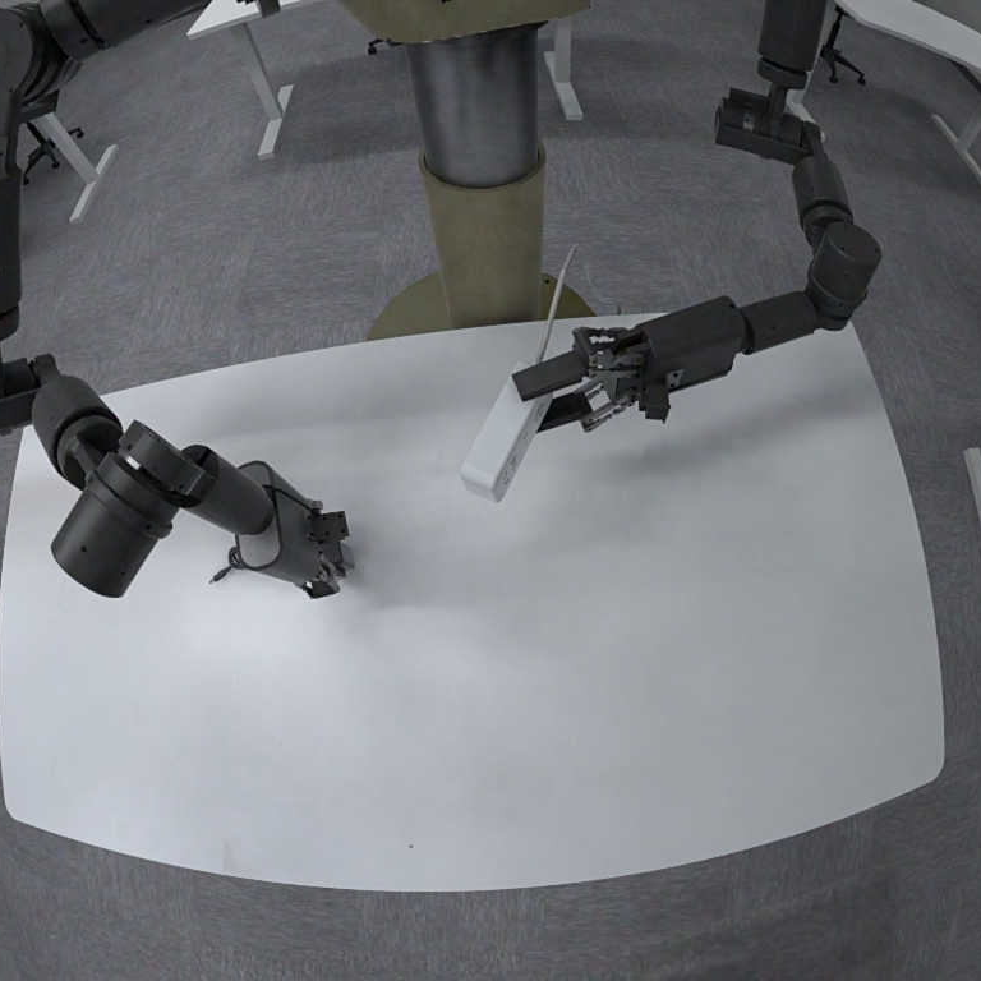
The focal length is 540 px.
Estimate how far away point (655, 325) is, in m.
0.414
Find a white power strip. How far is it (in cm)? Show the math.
Pixel: (484, 478)
Edges: (476, 494), (522, 402)
Apparent span = sqrt((522 - 476)^2 + (494 - 402)^2) = 103 px
True span ≈ 8.5 cm
Distance from the camera = focal length * true span / apparent span = 540 * 8.5 / 103 = 44.6 cm
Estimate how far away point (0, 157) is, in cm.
25.8
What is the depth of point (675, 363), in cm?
42.7
